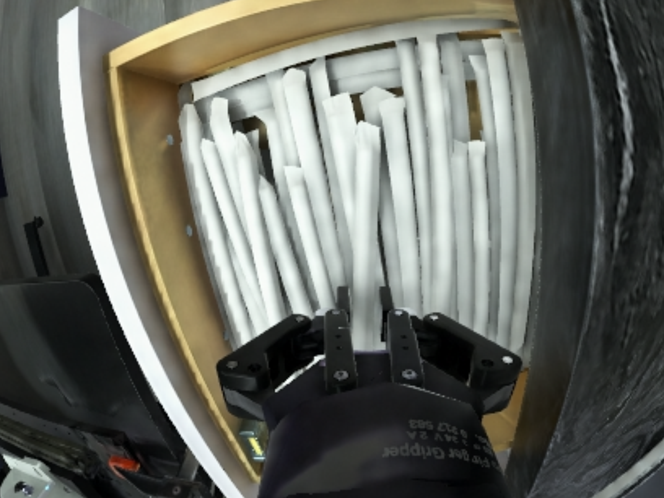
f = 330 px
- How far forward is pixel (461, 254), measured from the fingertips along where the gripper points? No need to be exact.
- about 1 centimeter
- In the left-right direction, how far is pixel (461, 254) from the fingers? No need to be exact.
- right 7 centimeters
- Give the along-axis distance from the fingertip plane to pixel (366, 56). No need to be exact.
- about 3 centimeters
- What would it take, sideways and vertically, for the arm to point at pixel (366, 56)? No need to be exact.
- right 0 centimeters, up 16 centimeters
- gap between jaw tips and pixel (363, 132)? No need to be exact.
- about 11 centimeters
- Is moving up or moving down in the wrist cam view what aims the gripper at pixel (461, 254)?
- up
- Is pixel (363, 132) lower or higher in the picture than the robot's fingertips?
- higher
